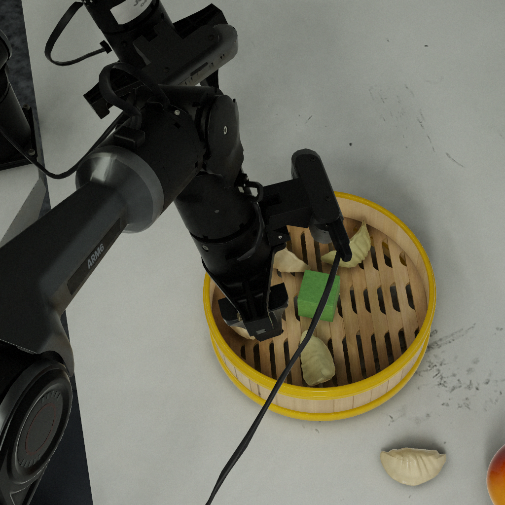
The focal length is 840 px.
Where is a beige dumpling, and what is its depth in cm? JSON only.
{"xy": [405, 469], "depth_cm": 73.3}
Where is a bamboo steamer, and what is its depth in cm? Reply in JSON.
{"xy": [394, 376], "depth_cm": 74.4}
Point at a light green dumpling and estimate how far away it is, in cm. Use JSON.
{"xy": [316, 349], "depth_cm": 76.7}
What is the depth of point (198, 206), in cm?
59.9
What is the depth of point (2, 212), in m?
0.950
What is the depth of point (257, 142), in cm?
95.8
